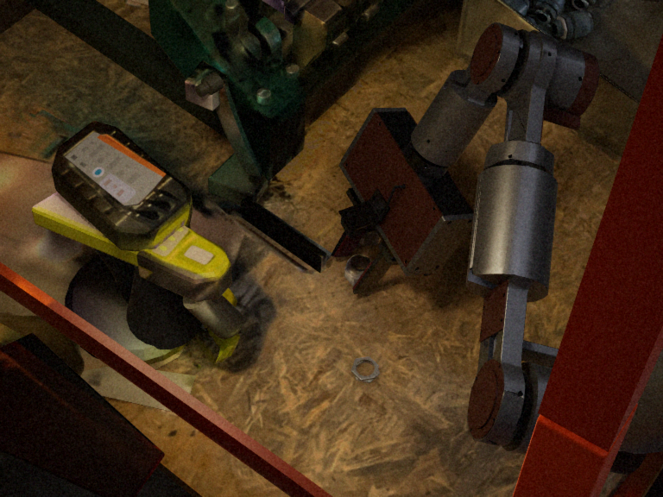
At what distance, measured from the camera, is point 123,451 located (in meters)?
1.096

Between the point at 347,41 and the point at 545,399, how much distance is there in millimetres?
833

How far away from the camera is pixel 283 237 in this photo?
5.149 ft

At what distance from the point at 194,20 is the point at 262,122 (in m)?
0.121

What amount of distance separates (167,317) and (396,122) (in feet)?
0.978

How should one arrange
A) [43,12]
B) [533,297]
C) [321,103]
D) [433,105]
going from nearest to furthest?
[533,297] < [433,105] < [321,103] < [43,12]

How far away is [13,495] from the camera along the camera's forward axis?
2.261 m

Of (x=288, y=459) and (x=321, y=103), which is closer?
(x=288, y=459)

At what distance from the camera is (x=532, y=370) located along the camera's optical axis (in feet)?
4.114

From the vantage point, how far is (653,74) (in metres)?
0.605

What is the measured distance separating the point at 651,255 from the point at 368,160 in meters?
0.811

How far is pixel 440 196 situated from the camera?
1423 mm

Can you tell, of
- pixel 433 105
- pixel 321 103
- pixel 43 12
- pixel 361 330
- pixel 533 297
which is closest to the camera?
pixel 533 297

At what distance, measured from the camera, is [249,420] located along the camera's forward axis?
146.3 cm

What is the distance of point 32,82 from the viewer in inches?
67.02

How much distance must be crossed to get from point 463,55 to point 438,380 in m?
0.443

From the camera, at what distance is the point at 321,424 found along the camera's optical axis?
57.64 inches

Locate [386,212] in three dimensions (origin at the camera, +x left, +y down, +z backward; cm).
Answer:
(-5.4, -3.6, -146.6)

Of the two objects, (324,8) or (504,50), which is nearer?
(504,50)

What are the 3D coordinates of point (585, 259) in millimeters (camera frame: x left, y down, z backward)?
(-274, 12, -1593)

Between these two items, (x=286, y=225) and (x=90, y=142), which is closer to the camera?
(x=90, y=142)

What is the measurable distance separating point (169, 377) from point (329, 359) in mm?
163

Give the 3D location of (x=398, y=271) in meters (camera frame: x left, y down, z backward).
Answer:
(-0.071, 0.024, -1.574)
